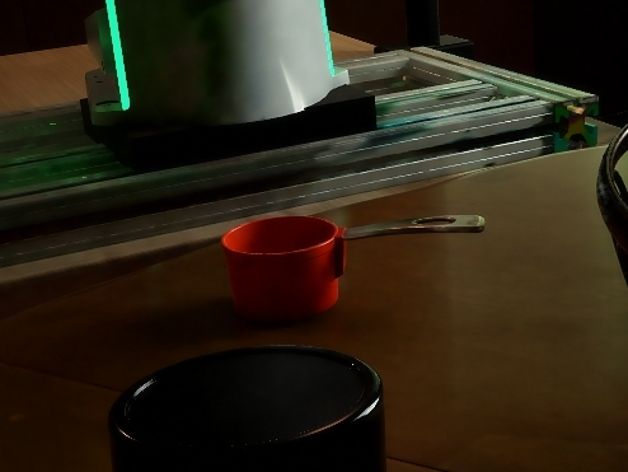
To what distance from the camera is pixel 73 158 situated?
32.42 inches

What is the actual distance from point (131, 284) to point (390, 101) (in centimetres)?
35.3

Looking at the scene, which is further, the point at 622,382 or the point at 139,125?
the point at 139,125

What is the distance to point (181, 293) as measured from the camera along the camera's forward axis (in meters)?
0.601

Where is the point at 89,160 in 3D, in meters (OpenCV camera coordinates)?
(-0.151, -0.050, 0.822)

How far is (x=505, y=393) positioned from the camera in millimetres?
467

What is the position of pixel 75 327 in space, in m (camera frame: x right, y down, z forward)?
(-0.112, 0.043, 0.571)

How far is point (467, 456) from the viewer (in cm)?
42.5

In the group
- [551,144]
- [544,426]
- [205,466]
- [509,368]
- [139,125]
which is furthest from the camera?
[551,144]

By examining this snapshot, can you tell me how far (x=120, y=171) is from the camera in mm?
787

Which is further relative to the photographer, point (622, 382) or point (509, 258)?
point (509, 258)

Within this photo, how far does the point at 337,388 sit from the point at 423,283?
14.86 inches

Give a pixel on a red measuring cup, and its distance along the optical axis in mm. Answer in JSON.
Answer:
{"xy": [309, 261], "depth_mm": 545}

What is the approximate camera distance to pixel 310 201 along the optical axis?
2.664 ft

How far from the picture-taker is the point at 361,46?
1.309 metres

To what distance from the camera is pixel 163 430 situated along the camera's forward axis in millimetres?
202

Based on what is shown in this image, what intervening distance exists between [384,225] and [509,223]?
12.6 centimetres

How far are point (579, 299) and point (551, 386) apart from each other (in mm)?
89
